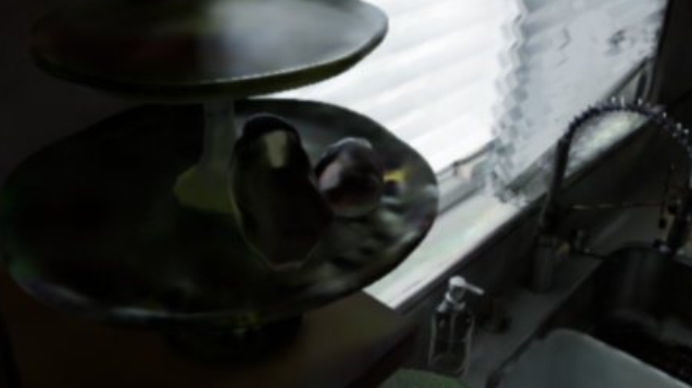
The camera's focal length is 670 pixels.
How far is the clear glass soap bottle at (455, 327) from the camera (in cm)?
111.1
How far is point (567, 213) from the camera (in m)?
1.581
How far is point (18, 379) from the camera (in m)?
0.452
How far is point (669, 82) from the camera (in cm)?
188.7
